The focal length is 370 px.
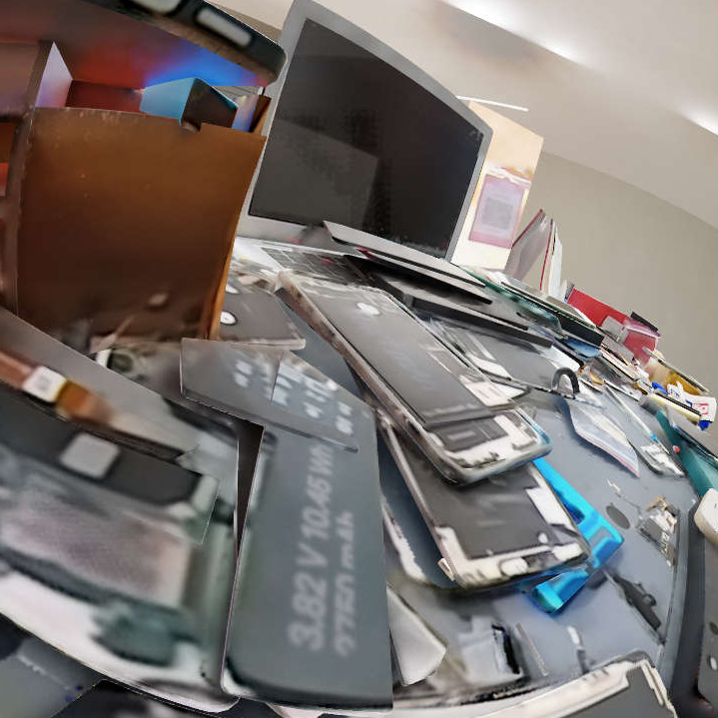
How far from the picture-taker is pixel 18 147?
59 mm

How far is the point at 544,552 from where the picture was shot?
0.097 meters

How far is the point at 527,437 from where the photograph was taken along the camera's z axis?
5.88 inches

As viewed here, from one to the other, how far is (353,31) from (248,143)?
265 millimetres

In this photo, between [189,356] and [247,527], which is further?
[189,356]

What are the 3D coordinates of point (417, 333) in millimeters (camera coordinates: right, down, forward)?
(33, -14, 205)

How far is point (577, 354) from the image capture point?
41.9 cm

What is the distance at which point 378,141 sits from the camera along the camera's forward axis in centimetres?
32.2

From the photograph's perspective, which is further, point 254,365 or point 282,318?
point 282,318

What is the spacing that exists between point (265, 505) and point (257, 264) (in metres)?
0.190

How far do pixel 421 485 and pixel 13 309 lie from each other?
143mm

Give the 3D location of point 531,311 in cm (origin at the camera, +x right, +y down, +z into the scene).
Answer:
(17.2, -4.7, 33.9)

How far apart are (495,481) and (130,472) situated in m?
0.114

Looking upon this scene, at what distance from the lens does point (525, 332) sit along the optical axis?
0.985ft

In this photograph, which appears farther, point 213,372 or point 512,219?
point 512,219

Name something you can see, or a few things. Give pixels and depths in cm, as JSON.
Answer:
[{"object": "open phone", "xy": [438, 414], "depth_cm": 13.5}, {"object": "small blue box", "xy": [171, 101], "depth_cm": 9.1}]

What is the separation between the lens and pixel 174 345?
0.129 m

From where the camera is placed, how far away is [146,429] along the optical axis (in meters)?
0.074
